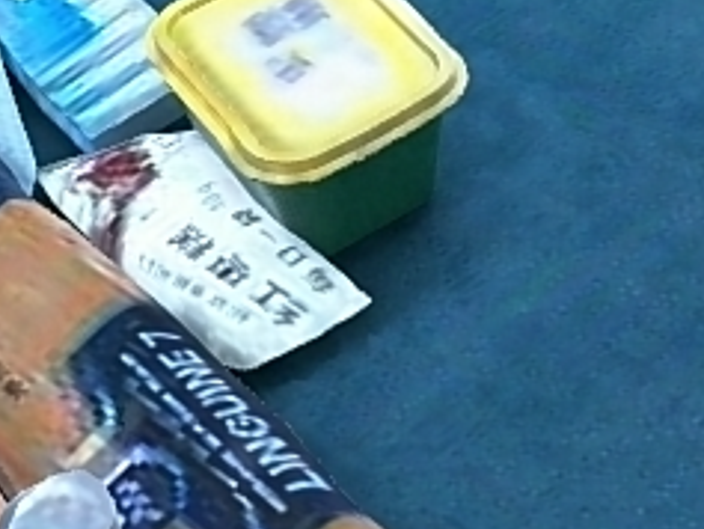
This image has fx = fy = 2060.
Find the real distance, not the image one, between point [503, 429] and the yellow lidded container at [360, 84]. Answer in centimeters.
11.1 cm.

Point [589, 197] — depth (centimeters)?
66.4 cm.

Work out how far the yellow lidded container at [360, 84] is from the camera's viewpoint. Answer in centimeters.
62.9 cm.

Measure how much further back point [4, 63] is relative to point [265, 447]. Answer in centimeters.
14.5 cm.

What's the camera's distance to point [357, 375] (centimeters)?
62.9 cm.

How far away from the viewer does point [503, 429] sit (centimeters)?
61.2 cm.

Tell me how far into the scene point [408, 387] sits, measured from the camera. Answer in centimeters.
62.5 cm.

